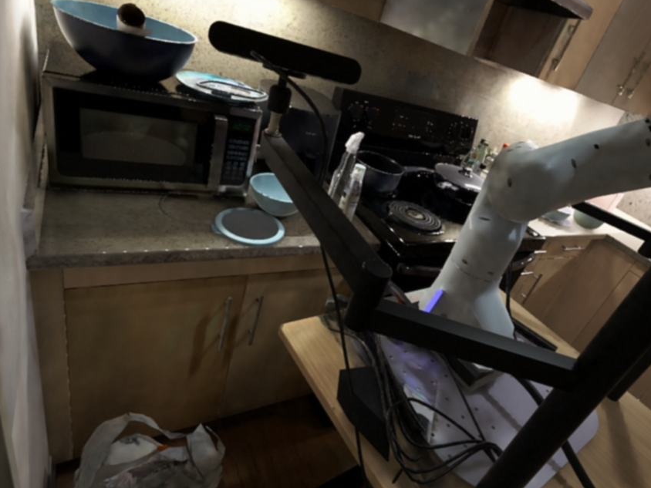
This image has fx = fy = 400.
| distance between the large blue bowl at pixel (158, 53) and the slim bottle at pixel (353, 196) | 60.5 centimetres |
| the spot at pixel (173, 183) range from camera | 114.1 centimetres |
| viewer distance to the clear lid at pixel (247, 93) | 117.8 centimetres |
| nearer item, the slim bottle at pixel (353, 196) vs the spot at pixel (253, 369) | the slim bottle at pixel (353, 196) |
